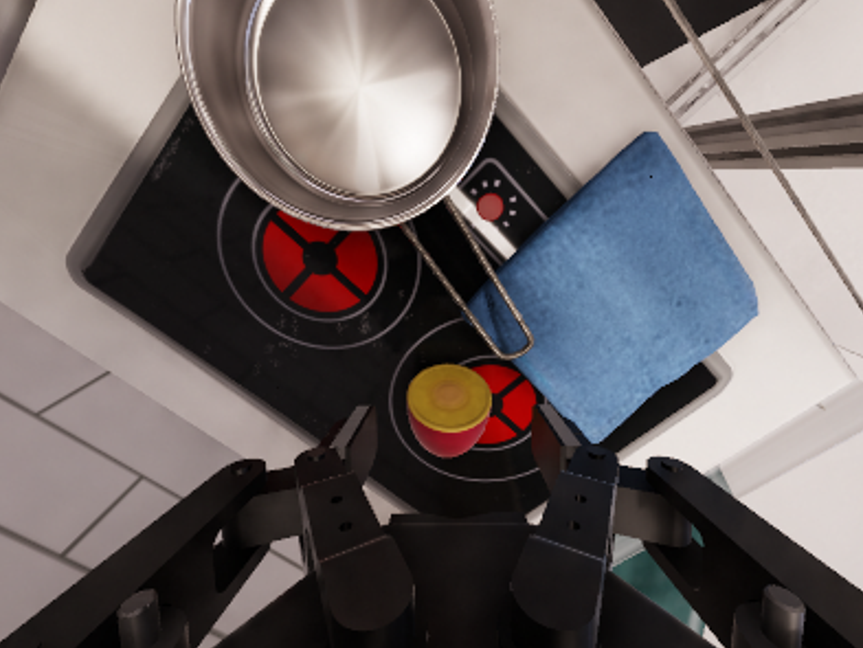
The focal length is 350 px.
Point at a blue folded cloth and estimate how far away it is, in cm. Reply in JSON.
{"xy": [602, 343], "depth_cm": 17.1}
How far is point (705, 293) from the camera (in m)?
0.164
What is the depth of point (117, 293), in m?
0.168
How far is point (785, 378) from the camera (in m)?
0.191
